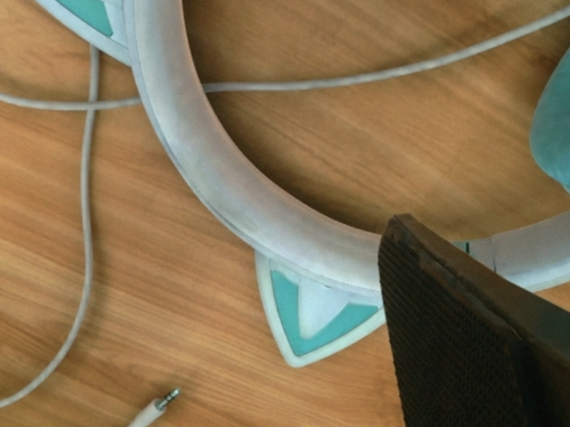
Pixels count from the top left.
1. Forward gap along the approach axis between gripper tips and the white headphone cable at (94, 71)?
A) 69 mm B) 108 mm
B
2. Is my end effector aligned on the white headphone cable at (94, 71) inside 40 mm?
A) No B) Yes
A
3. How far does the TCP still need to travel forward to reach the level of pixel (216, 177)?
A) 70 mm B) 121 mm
A
